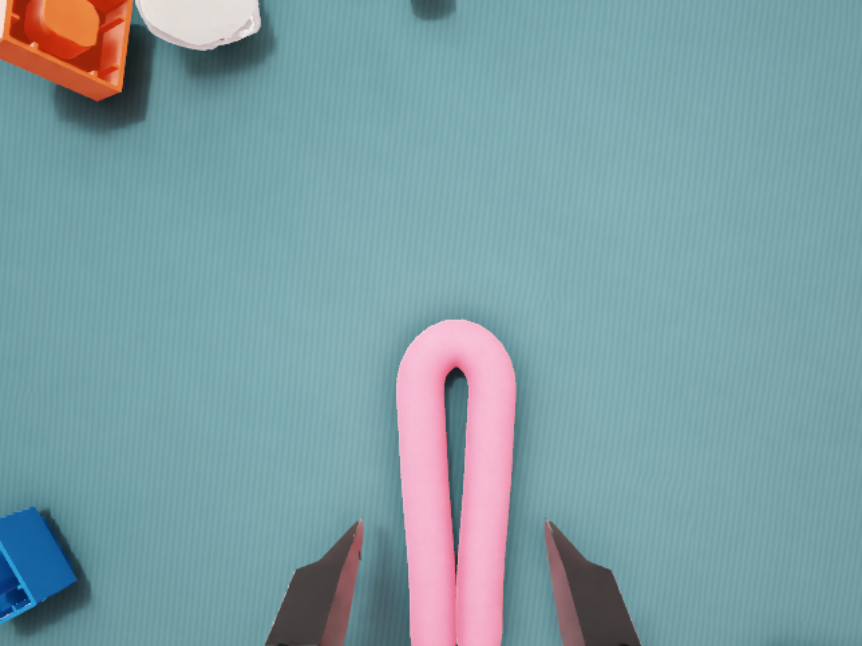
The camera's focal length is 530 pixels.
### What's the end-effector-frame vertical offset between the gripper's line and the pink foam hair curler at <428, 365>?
48 millimetres up.

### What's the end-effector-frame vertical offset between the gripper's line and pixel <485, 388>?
41 millimetres up.

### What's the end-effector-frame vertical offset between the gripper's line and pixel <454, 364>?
47 millimetres up.

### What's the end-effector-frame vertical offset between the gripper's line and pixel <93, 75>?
139 millimetres up.

